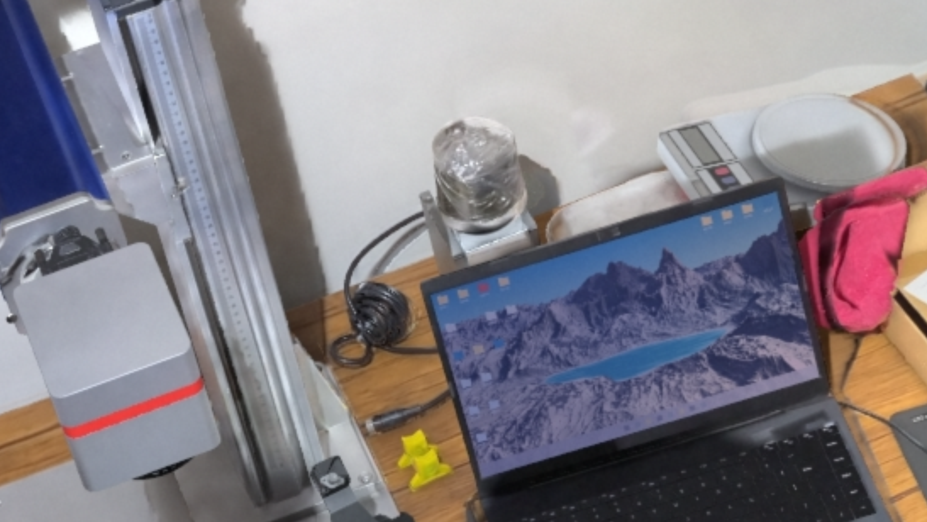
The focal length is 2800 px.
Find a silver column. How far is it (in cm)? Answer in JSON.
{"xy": [299, 424], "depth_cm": 243.5}
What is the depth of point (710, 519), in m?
2.397
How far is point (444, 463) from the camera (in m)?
2.523
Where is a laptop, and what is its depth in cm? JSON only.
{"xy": [602, 390], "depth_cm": 244.5}
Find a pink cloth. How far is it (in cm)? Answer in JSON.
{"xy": [854, 272], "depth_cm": 246.6}
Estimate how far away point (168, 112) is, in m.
2.158
